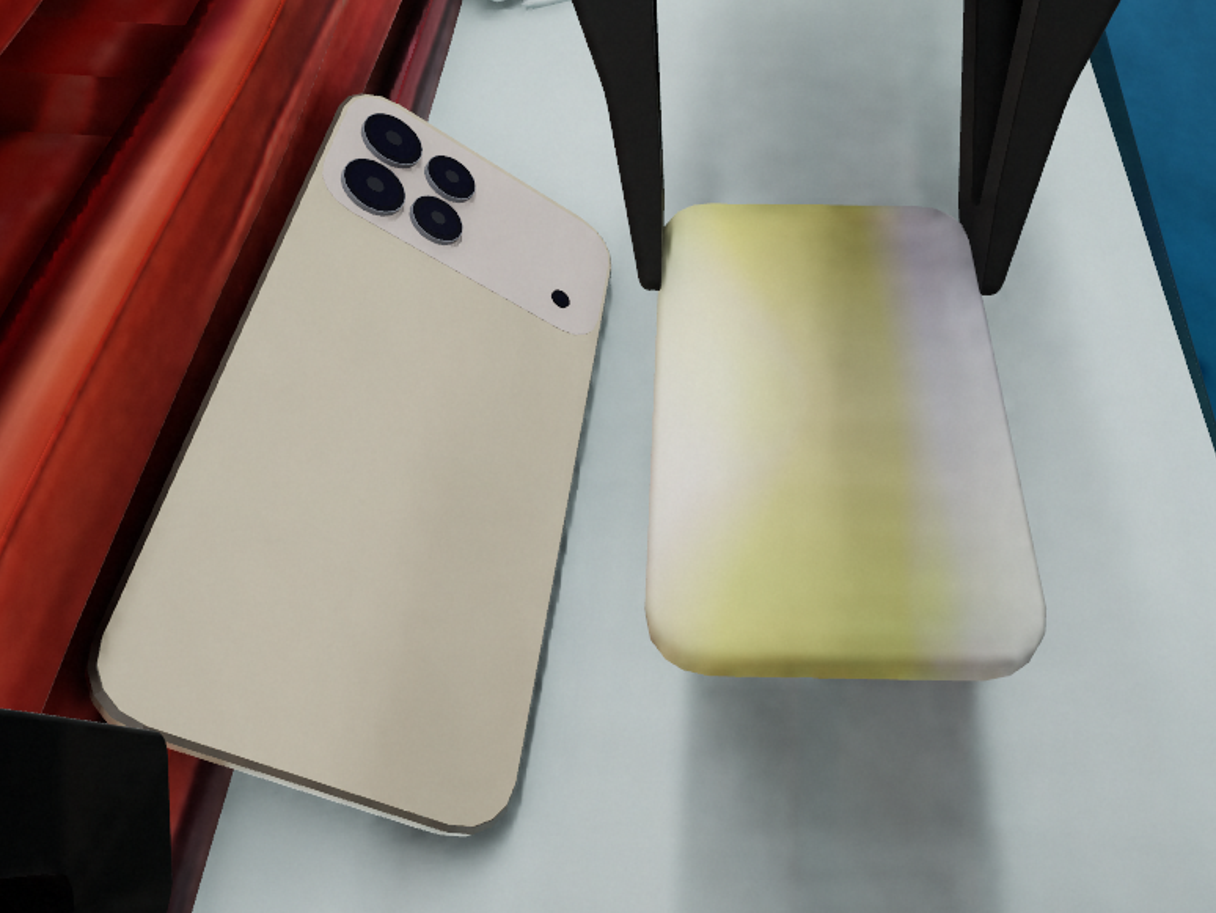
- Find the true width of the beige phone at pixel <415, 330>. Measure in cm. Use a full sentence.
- Measured across, the beige phone at pixel <415, 330> comes to 7.8 centimetres.
